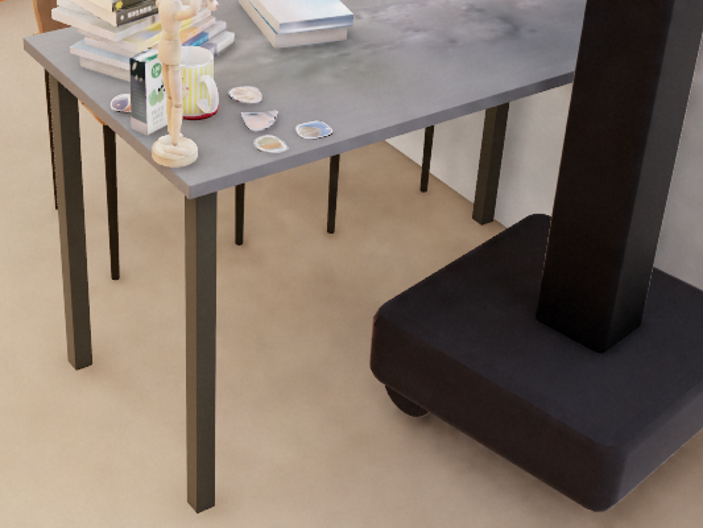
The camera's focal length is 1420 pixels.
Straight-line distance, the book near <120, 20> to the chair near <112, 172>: 2.5 ft.
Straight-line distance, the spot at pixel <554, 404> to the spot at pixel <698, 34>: 2.3 ft.
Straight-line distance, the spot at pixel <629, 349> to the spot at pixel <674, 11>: 2.3 ft.
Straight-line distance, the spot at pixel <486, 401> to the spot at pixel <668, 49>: 2.4 ft.
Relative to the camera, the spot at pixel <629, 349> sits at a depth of 9.1 ft.
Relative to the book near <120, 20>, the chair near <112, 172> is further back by 2.3 ft.
